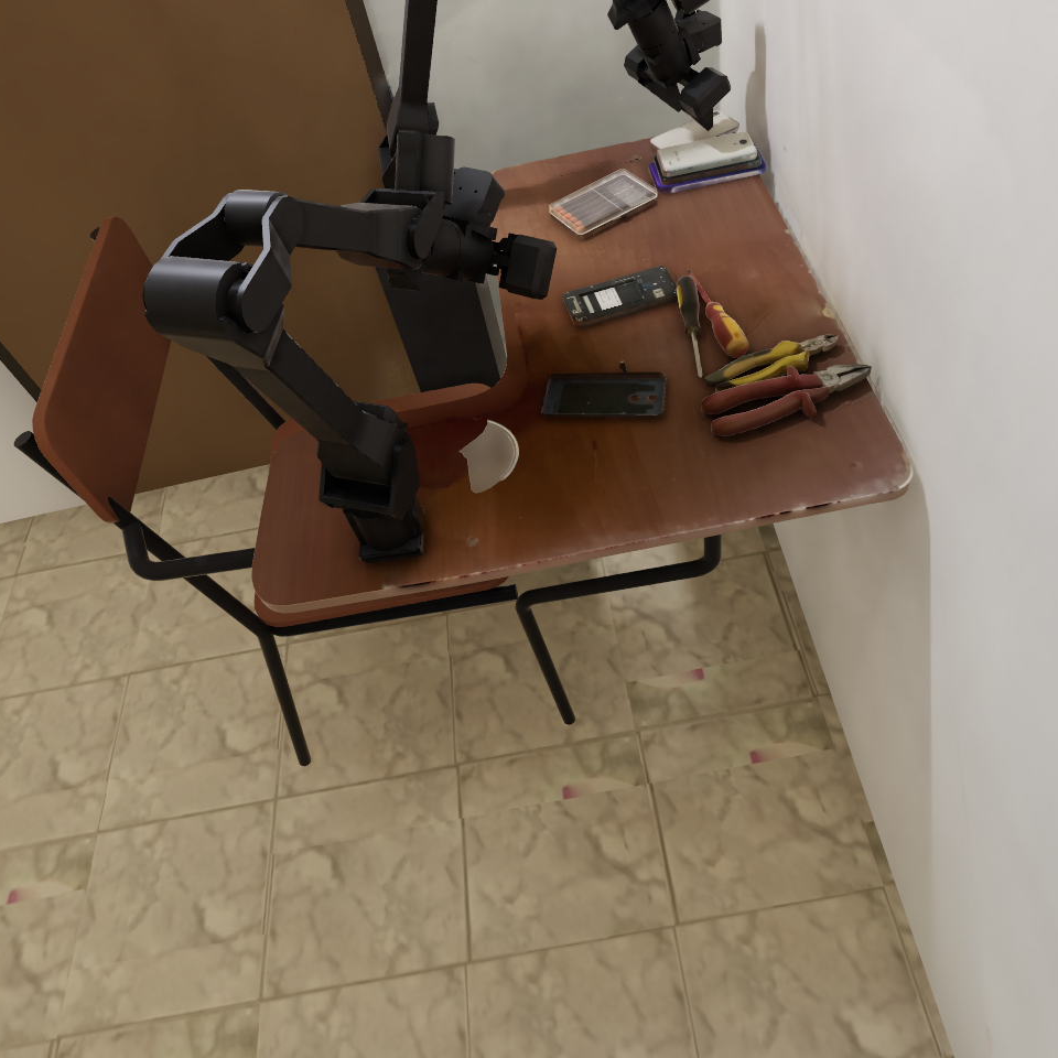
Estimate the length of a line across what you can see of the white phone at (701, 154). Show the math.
Actual size ≈ 13.7 cm
Endpoints: (659, 163), (753, 144)
Apparent size = √((753 - 659)² + (163 - 144)²) = 96 px
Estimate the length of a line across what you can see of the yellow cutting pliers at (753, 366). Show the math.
Actual size ≈ 15.8 cm
Endpoints: (704, 380), (836, 344)
Apparent size = √((836 - 704)² + (380 - 344)²) = 137 px
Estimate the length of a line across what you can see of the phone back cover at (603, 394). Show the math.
Actual size ≈ 14.1 cm
Endpoints: (544, 394), (664, 394)
Apparent size = 664 - 544 = 120 px
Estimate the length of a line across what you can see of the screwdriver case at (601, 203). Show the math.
Actual size ≈ 14.0 cm
Endpoints: (560, 224), (646, 181)
Apparent size = √((646 - 560)² + (224 - 181)²) = 96 px
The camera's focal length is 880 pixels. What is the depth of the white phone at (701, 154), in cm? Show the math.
Distance = focal length × actual size / apparent size = 880 × 13.7 / 96 = 125.6 cm
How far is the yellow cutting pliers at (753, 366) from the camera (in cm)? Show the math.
Distance = focal length × actual size / apparent size = 880 × 15.8 / 137 = 101.5 cm
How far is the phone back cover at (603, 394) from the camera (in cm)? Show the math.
Distance = focal length × actual size / apparent size = 880 × 14.1 / 120 = 103.4 cm
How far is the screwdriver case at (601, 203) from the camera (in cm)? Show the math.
Distance = focal length × actual size / apparent size = 880 × 14.0 / 96 = 128.3 cm
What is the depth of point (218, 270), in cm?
59.2
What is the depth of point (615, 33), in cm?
141.3
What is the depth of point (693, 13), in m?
1.234
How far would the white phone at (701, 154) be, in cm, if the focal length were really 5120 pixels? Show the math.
Distance = focal length × actual size / apparent size = 5120 × 13.7 / 96 = 730.7 cm
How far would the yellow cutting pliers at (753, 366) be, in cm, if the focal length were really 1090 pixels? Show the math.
Distance = focal length × actual size / apparent size = 1090 × 15.8 / 137 = 125.7 cm
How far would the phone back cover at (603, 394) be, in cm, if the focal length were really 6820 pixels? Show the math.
Distance = focal length × actual size / apparent size = 6820 × 14.1 / 120 = 801.4 cm
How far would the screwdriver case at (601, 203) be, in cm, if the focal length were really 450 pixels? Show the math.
Distance = focal length × actual size / apparent size = 450 × 14.0 / 96 = 65.6 cm
